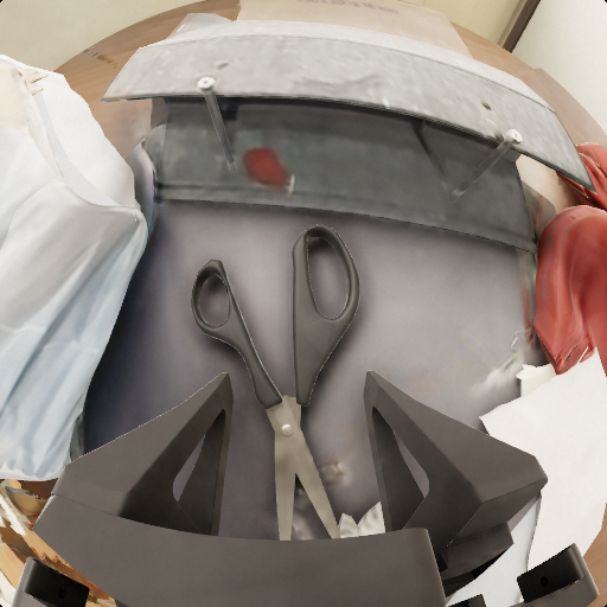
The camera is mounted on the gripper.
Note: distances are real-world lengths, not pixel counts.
| d(the spot at (345, 50), the spot at (104, 332)) | 17.9 centimeters |
| estimated 3D distance, the grey case @ (255, 135) to the black handled scissors @ (311, 347) | 13.1 centimeters |
| shallower of the grey case @ (255, 135) and the spot at (529, 144) | the spot at (529, 144) |
| straight-line distance the spot at (57, 217) to the spot at (569, 420) | 24.0 centimeters |
| less depth (the black handled scissors @ (311, 347) vs the spot at (321, 279)) | the black handled scissors @ (311, 347) |
